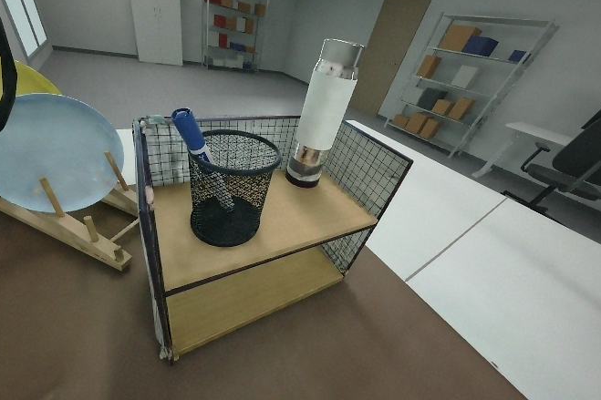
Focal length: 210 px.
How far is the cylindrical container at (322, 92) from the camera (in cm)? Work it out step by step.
Real size ≈ 20.1 cm
Edge pixels: (304, 187), (344, 41)
Size in the image = √((344 - 304)² + (187 - 41)²) = 151 px
Distance from the camera = focal length × real size / size in the image = 210 × 20.1 / 151 = 28.0 cm
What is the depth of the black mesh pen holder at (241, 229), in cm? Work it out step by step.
Real size ≈ 13.0 cm
Edge pixels: (233, 129), (233, 246)
Size in the image = 246 - 129 = 117 px
Distance from the camera = focal length × real size / size in the image = 210 × 13.0 / 117 = 23.3 cm
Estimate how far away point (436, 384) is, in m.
0.300
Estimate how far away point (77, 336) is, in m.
0.270
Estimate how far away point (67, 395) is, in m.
0.230
